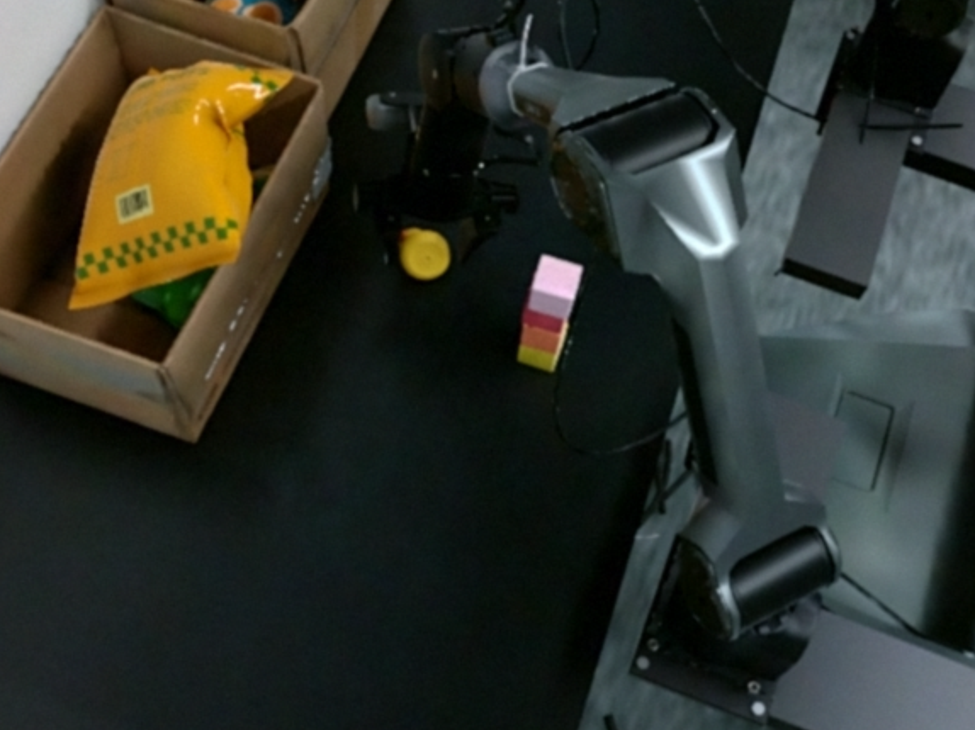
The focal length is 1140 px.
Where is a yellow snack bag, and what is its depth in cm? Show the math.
Position in the image: (140, 184)
Edge pixels: (143, 286), (212, 62)
Span in pixels = √((212 − 143)² + (286 − 62)²) = 234 px
Actual span ≈ 18.6 cm
Depth = focal length × actual span / span in pixels = 1140 × 18.6 / 234 = 90.6 cm
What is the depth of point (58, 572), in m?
0.94
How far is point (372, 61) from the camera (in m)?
1.20
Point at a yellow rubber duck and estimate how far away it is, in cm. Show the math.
Position in the image: (423, 252)
Edge pixels: (399, 253), (450, 253)
Span in pixels = 450 − 399 = 51 px
Actual span ≈ 4.8 cm
Depth = focal length × actual span / span in pixels = 1140 × 4.8 / 51 = 107.3 cm
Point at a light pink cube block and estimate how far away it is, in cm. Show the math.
Position in the image: (557, 299)
Edge pixels: (546, 314), (562, 261)
Span in pixels = √((562 − 546)² + (314 − 261)²) = 55 px
Actual span ≈ 4.6 cm
Depth = focal length × actual span / span in pixels = 1140 × 4.6 / 55 = 95.3 cm
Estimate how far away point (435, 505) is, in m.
1.00
